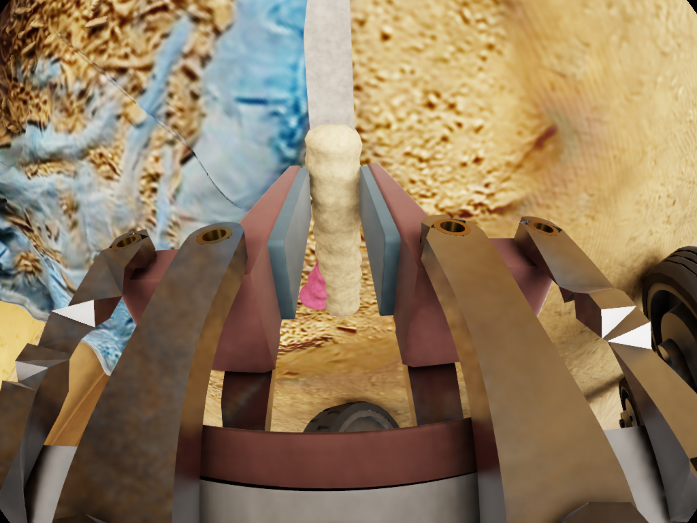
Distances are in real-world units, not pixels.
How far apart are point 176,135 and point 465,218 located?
0.17 metres

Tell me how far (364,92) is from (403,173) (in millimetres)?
46

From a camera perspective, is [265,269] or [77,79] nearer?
[265,269]

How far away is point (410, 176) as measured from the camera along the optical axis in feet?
0.48

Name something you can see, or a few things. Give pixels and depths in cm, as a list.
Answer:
- trimming knife (337,248): 12.0 cm

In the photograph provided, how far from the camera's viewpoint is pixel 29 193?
13.0 cm

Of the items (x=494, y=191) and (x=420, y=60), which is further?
(x=494, y=191)

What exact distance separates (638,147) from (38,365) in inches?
9.42

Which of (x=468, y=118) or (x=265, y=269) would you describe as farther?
(x=468, y=118)

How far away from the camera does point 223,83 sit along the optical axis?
11.2 centimetres

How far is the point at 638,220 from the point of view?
13.9cm

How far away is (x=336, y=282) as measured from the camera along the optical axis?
0.442ft

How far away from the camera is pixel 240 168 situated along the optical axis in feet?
0.44

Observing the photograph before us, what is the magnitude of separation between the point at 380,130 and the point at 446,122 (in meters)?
0.03

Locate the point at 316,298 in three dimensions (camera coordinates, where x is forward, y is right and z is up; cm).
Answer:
(14.9, -1.6, -1.9)

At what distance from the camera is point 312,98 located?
0.09 metres

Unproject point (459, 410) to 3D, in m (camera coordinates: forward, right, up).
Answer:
(0.044, 0.019, -0.026)

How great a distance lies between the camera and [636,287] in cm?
18.7
